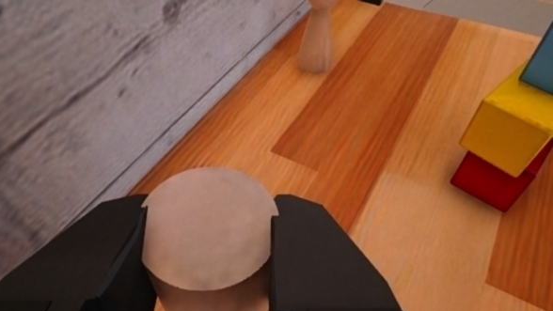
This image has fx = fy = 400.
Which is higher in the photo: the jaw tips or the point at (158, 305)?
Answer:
The jaw tips are higher in the photo.
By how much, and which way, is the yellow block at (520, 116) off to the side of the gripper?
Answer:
Maybe 4.6 in to the right.
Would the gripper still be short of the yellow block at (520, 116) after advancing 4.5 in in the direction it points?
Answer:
No.
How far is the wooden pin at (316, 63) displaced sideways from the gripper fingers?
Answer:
Just about 2.0 in to the right.
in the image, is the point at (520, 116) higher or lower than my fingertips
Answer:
In the image, the point at (520, 116) appears higher than the fingertips.
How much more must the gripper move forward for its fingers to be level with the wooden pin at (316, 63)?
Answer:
Close to 7.7 in.
